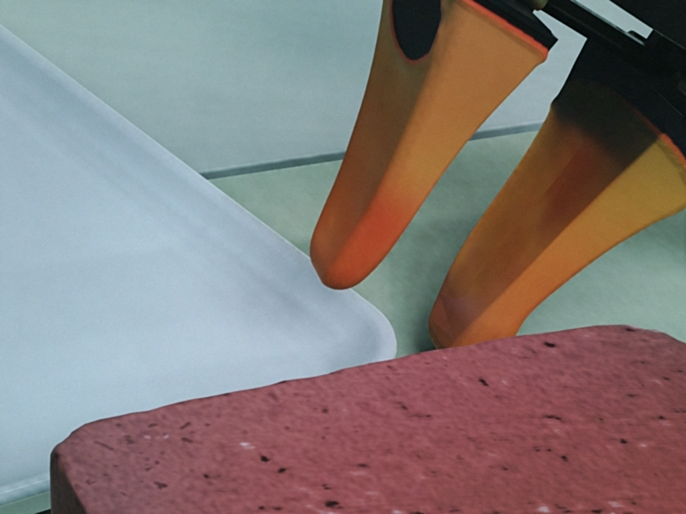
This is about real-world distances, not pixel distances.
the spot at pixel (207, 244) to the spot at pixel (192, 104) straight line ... 0.10 m
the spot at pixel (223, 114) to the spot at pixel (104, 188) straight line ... 0.06 m
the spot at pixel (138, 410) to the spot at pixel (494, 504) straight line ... 0.13 m
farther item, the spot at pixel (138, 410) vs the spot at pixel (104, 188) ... the spot at pixel (104, 188)
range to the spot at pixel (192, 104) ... 0.60 m
